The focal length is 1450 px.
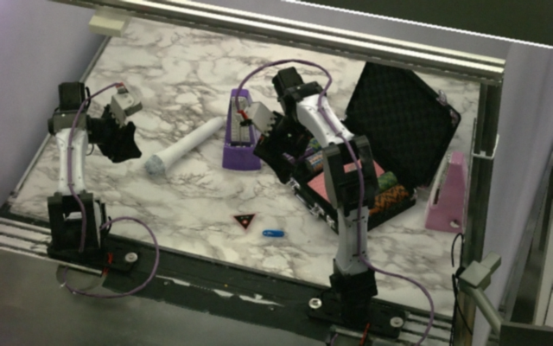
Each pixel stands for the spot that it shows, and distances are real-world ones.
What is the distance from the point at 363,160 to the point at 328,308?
435 millimetres

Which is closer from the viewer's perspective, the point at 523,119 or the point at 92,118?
the point at 523,119

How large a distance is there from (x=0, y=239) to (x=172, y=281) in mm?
420

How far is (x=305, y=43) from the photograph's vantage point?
2200mm

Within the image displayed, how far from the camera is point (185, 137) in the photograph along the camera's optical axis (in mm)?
3420

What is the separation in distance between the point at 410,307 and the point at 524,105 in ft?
2.09

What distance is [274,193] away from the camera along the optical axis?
334.2 cm

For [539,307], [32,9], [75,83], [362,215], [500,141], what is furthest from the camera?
[32,9]

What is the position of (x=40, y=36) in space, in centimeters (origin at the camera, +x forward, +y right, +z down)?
(340.5, -55.5, -32.0)

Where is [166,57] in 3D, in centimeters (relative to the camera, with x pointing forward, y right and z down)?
(366.0, -27.8, -29.1)

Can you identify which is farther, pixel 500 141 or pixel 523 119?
pixel 523 119

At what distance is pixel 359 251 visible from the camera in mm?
2916

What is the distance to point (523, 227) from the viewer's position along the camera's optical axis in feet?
10.57

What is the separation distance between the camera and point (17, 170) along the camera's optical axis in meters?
3.42

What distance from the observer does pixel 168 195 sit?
3.35 metres

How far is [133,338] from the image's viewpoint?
307.8 cm

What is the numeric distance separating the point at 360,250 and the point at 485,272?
1.918 ft
